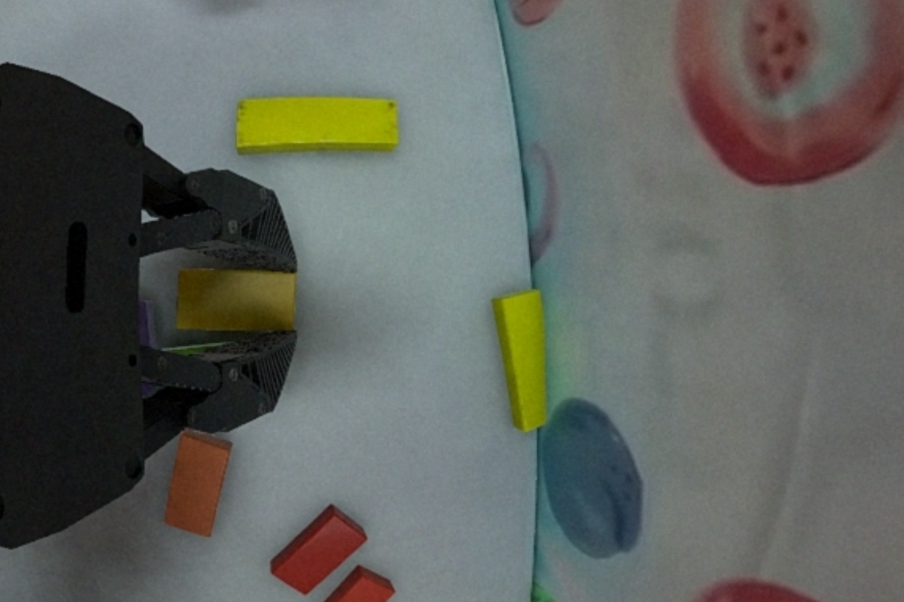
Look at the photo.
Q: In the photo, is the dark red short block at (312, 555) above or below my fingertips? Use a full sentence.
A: The dark red short block at (312, 555) appears below the fingertips in the photo.
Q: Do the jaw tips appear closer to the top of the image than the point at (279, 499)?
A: Yes.
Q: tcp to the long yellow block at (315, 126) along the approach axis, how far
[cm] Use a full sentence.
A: The forward offset of the long yellow block at (315, 126) from the gripper's fingertips along the gripper's pointing direction is 0.8 centimeters.
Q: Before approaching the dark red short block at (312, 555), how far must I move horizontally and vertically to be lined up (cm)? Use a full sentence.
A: Along its own axes, the gripper should go toward the dark red short block at (312, 555) by 0.0 centimeters right and 15.3 centimeters down.
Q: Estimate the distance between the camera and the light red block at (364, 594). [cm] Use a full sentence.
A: Judging by eye, the light red block at (364, 594) is 23.8 centimeters from the camera.
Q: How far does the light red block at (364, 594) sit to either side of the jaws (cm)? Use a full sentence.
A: The left-right offset of the light red block at (364, 594) with respect to the end effector is 2.7 centimeters right.
